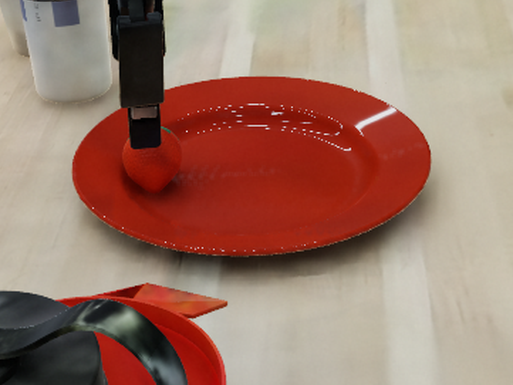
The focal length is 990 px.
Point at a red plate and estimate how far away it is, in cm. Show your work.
Pixel: (243, 185)
Endpoints: (72, 166), (431, 166)
Apparent size = 431 - 72 = 359 px
Physical size ~ 25.7 cm
Depth = focal length * physical size / apparent size = 990 * 25.7 / 359 = 70.9 cm
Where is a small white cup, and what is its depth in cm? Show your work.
Pixel: (58, 22)
Endpoints: (27, 39), (107, 32)
Apparent size = sqrt((107 - 27)**2 + (39 - 32)**2) = 80 px
Physical size ~ 6.9 cm
Depth = focal length * physical size / apparent size = 990 * 6.9 / 80 = 85.4 cm
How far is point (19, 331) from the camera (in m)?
0.268
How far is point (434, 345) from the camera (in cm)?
57.9
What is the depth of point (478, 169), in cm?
72.9
